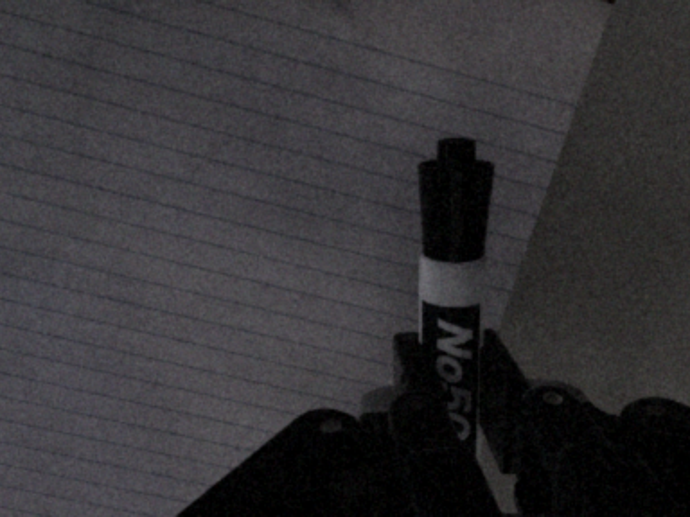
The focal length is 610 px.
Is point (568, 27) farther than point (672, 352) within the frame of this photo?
No

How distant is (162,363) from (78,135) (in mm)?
77

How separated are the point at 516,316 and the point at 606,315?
0.146 feet

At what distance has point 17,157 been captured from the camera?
0.188 m

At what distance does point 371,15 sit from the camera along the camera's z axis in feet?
0.580

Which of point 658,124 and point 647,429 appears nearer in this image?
point 647,429

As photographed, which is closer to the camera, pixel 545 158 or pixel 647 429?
pixel 647 429

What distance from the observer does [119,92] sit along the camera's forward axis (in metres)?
0.183

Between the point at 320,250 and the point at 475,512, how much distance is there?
0.388ft

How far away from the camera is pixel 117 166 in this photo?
18.8 centimetres

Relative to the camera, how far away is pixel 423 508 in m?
0.089

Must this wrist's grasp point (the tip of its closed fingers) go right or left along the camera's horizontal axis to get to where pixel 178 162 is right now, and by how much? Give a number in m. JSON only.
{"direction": "left", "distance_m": 0.078}

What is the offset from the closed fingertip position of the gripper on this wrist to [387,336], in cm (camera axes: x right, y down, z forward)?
(-1.4, -0.3, 3.1)

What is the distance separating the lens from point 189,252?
0.196 m

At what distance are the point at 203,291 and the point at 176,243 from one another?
0.018 metres

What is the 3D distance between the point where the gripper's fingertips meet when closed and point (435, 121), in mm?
72

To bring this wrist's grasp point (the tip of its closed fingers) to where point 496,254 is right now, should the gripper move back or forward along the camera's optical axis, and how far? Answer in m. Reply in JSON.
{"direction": "forward", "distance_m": 0.024}

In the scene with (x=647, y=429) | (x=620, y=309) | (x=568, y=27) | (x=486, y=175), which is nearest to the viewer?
(x=647, y=429)

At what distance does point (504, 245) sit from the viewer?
7.66 inches

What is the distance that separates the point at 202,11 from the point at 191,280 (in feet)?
0.267

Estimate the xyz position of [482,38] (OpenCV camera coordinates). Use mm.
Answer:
(40, -64, 178)

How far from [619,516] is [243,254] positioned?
13.6 centimetres

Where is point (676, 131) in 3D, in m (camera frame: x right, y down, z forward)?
(0.151, -0.058, 0.276)

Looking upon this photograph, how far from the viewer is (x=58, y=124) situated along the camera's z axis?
18.5 centimetres

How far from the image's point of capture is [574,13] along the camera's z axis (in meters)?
0.176

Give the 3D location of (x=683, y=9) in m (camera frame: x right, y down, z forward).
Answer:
(0.147, -0.108, 0.262)

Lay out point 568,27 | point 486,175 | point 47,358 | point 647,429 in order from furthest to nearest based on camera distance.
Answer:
point 47,358
point 568,27
point 486,175
point 647,429
